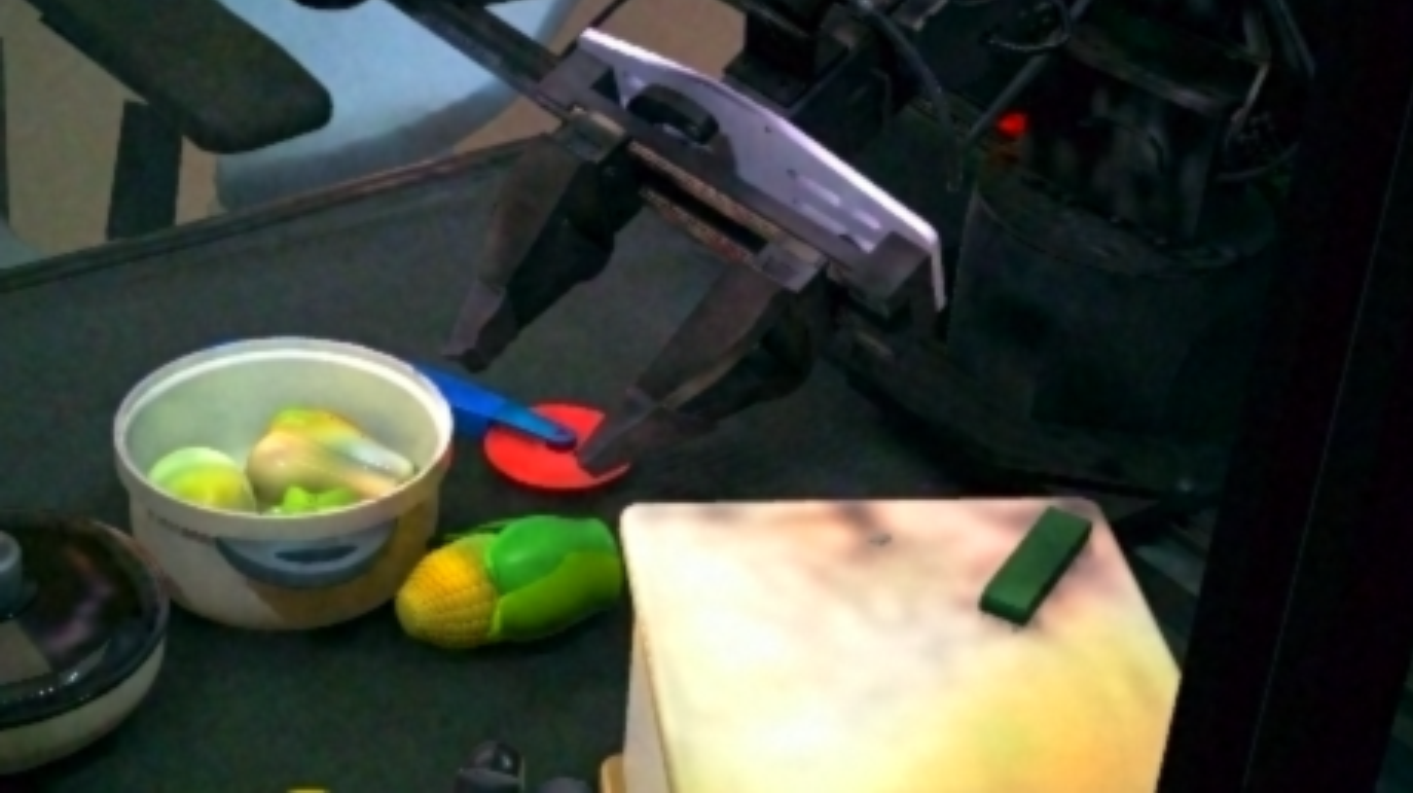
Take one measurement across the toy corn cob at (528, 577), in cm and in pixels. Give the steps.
Physical size: about 4.3 cm
Endpoints: (516, 518), (541, 638)
Size in the image = sqrt((541 - 516)^2 + (638 - 518)^2) = 123 px
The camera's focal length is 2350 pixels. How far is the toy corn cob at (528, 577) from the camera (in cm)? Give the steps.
Depth = focal length * physical size / size in the image = 2350 * 4.3 / 123 = 82.2 cm
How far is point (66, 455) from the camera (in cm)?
90.1
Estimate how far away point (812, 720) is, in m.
0.63
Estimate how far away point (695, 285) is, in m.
1.06
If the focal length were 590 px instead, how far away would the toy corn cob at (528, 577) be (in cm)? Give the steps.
Depth = focal length * physical size / size in the image = 590 * 4.3 / 123 = 20.6 cm
